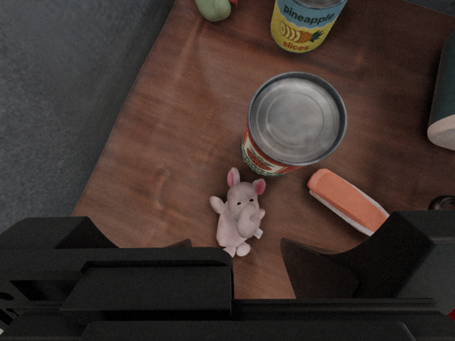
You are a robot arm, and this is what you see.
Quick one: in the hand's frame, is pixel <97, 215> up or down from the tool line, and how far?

1.0cm down

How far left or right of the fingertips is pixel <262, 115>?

1.6cm right

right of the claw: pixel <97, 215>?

no

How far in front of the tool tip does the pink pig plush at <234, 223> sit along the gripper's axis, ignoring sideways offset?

2.8cm

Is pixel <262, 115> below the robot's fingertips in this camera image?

no

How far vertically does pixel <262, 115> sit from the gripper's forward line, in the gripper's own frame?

9.9cm up

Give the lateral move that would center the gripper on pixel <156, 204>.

8.2cm left

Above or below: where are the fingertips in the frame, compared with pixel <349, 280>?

above

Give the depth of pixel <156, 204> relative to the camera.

19.7cm

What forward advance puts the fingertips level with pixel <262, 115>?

2.1cm

